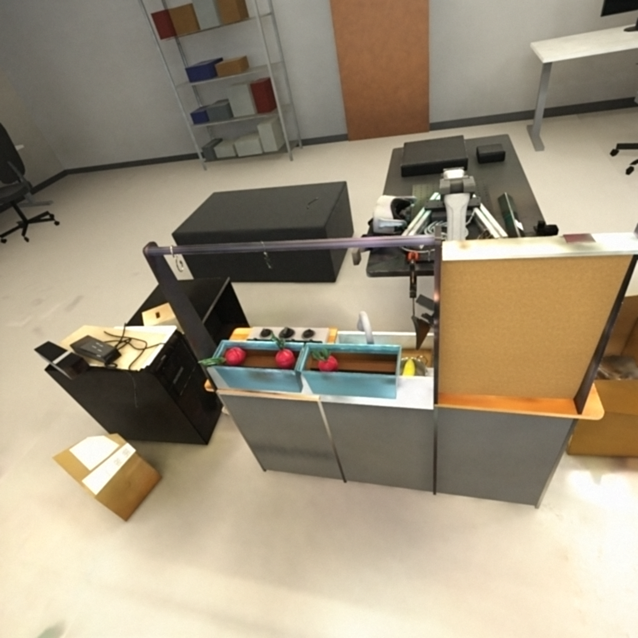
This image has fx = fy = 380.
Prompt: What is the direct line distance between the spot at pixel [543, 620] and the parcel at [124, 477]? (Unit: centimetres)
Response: 149

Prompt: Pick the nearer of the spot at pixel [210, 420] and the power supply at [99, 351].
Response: power supply at [99, 351]

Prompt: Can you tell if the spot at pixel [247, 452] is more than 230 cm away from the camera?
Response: Nope

